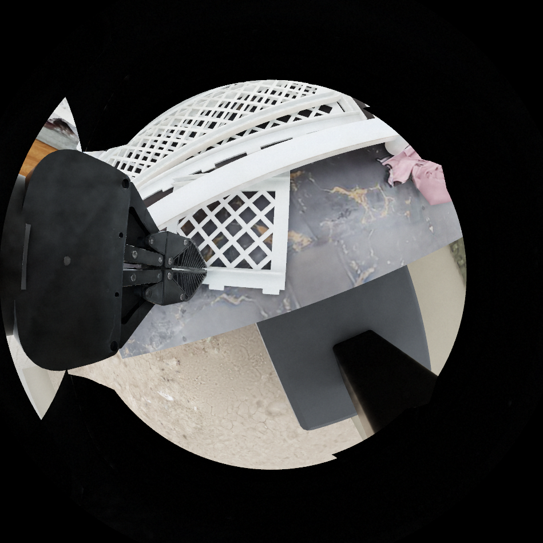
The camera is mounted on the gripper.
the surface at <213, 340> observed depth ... 958 mm
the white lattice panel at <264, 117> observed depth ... 180 mm
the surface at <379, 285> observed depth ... 629 mm
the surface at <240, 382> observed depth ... 928 mm
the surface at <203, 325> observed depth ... 197 mm
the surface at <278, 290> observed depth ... 186 mm
